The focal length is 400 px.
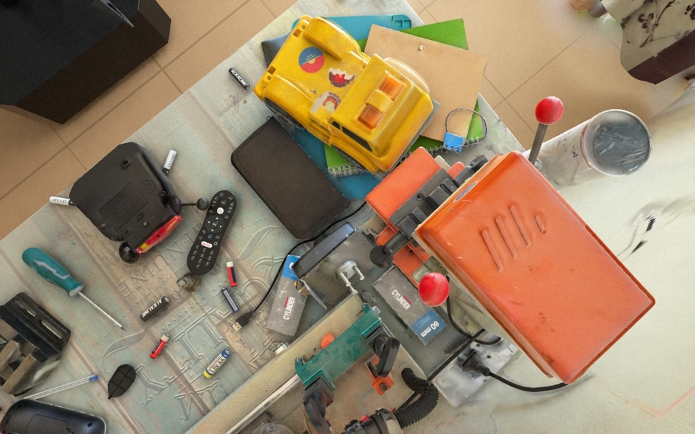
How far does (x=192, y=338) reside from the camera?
65.9cm

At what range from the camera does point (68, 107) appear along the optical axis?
1.399m

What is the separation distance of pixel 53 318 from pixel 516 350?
0.748 meters

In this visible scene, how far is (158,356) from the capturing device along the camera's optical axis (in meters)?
0.658

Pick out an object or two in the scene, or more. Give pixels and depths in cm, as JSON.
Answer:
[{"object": "black gadget", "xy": [118, 197], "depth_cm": 62.8}, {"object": "yellow toy truck", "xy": [378, 129], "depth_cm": 51.9}, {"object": "black remote control", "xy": [220, 207], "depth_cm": 65.0}, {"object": "black pouch", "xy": [267, 154], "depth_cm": 64.4}, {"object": "orange-topped machine", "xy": [546, 300], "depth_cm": 35.3}, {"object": "black usb cable", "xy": [237, 325], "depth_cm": 65.6}]

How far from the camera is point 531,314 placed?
1.157 feet

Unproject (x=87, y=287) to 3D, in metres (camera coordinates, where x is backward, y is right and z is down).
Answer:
(-0.665, -0.431, 0.117)

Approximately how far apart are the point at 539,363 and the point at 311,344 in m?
0.330

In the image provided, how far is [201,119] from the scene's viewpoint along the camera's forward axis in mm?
679

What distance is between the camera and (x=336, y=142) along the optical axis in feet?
1.926

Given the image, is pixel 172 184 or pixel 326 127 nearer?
pixel 326 127

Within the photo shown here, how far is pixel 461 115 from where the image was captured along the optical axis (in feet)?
2.105

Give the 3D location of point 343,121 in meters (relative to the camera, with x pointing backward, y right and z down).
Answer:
(-0.526, -0.006, -0.126)

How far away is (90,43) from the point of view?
49.14 inches

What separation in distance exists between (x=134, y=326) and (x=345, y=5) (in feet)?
2.123

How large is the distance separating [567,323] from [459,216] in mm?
132

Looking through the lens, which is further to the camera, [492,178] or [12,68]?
[12,68]

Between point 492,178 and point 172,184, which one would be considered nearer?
point 492,178
